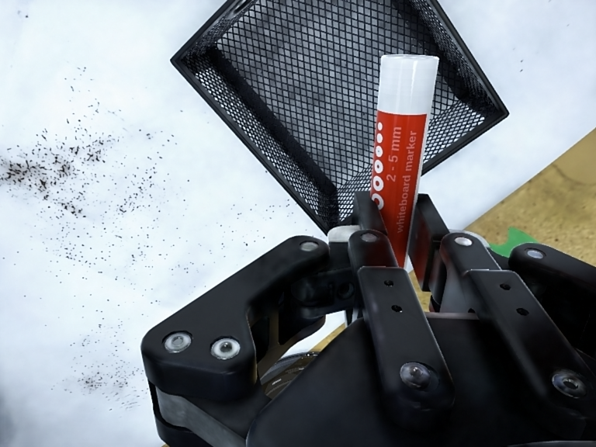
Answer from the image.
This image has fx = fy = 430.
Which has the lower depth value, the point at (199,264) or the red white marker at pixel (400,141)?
red white marker at pixel (400,141)

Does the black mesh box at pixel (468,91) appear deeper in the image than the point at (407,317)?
yes

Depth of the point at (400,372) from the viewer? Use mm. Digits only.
73

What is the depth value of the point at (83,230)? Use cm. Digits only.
29.6

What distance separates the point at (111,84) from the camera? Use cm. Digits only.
25.0

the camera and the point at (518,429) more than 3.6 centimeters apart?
yes

